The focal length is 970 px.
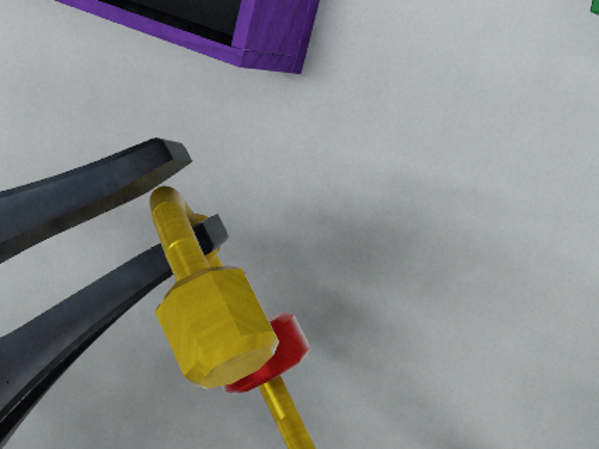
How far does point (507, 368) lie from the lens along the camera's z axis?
0.212m

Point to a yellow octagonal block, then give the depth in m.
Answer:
(202, 326), 0.125 m

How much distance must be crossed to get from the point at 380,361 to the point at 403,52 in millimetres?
73

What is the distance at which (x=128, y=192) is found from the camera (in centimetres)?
16.2

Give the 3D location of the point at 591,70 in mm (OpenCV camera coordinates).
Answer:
(60, -31, 198)

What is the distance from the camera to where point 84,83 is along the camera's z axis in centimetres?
28.4

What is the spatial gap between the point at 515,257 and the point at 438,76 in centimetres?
4.4

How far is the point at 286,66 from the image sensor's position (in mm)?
233

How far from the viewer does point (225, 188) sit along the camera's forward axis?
256 mm

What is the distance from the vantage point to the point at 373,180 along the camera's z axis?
0.229 meters

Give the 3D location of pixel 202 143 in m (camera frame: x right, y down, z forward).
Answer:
(-0.025, -0.021, 0.259)

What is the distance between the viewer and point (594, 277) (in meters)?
0.200

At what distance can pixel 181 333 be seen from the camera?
0.126 meters
